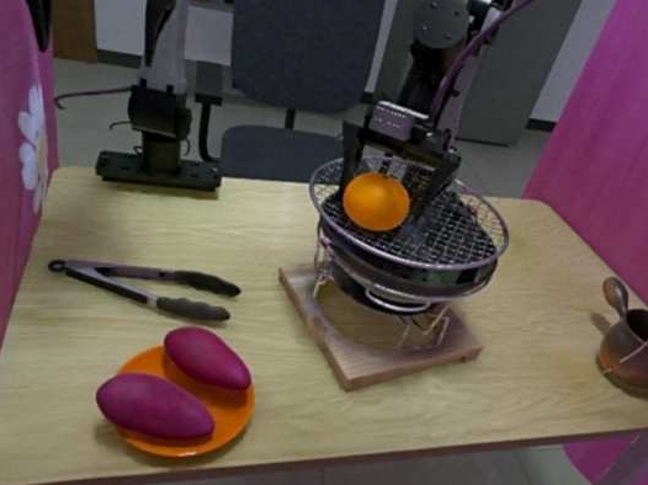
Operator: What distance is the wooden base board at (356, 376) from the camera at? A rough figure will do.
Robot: 0.64 metres
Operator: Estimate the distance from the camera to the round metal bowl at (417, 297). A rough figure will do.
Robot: 0.61 metres
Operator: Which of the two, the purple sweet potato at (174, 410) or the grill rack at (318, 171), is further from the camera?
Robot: the grill rack
